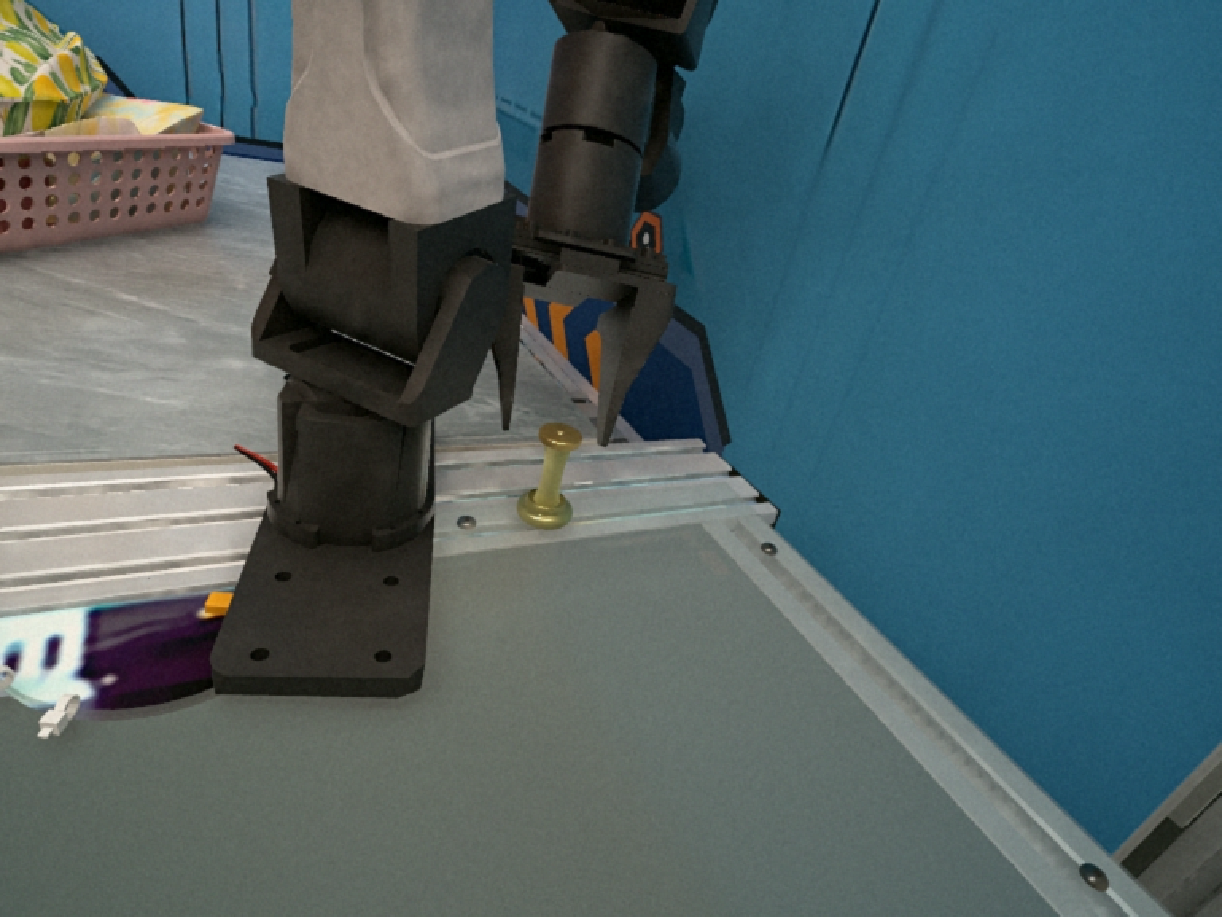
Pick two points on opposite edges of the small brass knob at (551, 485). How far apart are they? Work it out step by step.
Real size ≈ 5.3 cm
Edge pixels: (538, 528), (570, 426)
Size in the image = √((570 − 538)² + (528 − 426)²) = 107 px
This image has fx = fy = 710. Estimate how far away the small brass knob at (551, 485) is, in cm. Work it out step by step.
Depth = focal length × real size / size in the image = 710 × 5.3 / 107 = 35.2 cm
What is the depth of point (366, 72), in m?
0.217
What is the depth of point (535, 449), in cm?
43.4
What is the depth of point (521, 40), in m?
0.707
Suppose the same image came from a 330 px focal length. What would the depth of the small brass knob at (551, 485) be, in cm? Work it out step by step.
Depth = focal length × real size / size in the image = 330 × 5.3 / 107 = 16.3 cm
